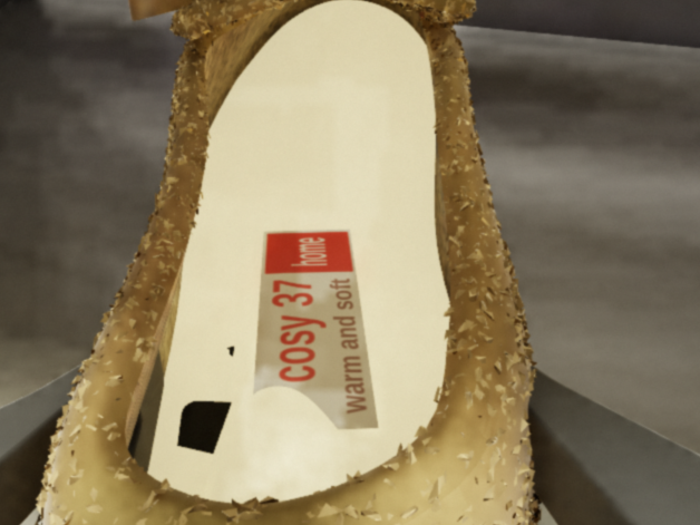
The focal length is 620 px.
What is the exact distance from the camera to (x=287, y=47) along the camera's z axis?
233mm

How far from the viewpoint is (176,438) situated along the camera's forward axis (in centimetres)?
13.0

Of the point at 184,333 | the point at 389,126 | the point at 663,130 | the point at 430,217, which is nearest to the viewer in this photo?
the point at 184,333

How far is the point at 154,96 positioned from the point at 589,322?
0.581 feet

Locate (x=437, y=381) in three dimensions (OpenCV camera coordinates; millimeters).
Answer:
(20, 27, 140)

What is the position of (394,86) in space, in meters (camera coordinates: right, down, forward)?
(0.015, -0.060, 0.209)

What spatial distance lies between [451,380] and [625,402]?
0.105 metres

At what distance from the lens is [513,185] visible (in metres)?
0.208

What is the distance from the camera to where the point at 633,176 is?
21.3cm

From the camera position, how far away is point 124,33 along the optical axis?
27.1 cm

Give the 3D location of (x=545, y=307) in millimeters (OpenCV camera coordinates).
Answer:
(54, 12, 174)

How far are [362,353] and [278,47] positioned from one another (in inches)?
5.65

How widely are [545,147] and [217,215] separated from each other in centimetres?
12.1

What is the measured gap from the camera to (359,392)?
13.3cm

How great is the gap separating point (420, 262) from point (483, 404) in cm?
10.0

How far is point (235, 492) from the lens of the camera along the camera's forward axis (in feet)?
0.387

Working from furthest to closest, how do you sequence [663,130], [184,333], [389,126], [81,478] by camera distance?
[663,130] → [389,126] → [184,333] → [81,478]

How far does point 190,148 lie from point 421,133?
0.096 metres

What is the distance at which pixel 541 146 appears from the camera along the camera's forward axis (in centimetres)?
22.3

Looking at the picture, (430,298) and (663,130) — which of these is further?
(663,130)

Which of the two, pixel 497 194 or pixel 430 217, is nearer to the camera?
pixel 430 217

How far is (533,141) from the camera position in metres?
0.225
